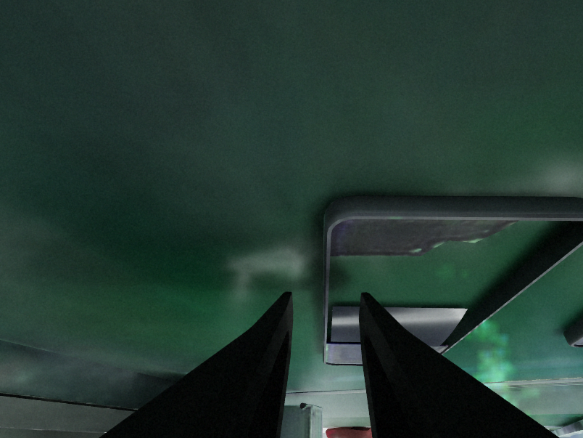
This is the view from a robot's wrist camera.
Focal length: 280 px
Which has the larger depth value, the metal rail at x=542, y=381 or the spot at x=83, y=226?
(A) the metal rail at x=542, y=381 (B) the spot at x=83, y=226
(A)
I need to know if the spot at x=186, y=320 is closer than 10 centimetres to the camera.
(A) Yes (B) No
(B)
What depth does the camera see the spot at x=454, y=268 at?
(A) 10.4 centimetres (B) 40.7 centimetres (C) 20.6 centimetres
(A)
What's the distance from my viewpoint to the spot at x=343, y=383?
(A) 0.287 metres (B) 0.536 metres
(A)
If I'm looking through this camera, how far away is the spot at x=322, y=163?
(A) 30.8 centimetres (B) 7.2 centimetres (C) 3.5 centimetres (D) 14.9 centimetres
(B)
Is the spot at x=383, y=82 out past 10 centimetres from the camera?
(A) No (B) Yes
(A)
